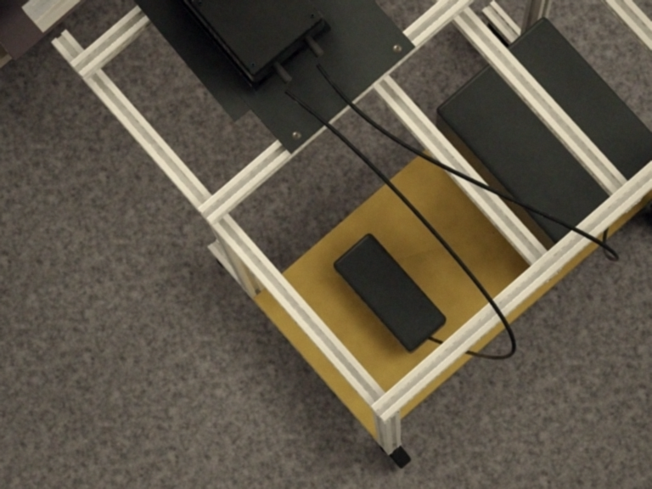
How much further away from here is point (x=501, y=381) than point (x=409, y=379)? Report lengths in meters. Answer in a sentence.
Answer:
Depth-wise, point (x=501, y=381) exceeds point (x=409, y=379) by 0.59 m.
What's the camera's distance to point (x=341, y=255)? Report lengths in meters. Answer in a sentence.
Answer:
Looking through the camera, point (x=341, y=255) is about 2.71 m away.
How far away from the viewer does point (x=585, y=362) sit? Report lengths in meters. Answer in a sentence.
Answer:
The estimated depth of point (x=585, y=362) from the camera is 2.80 m.
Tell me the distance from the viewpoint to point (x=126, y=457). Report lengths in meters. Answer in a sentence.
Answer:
The distance from the camera to point (x=126, y=457) is 2.80 m.
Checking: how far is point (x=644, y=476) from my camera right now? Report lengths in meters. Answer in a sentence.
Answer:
Seen from the camera, point (x=644, y=476) lies at a depth of 2.78 m.
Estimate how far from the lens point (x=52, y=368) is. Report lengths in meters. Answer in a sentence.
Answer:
From where the picture was taken, point (x=52, y=368) is about 2.82 m away.
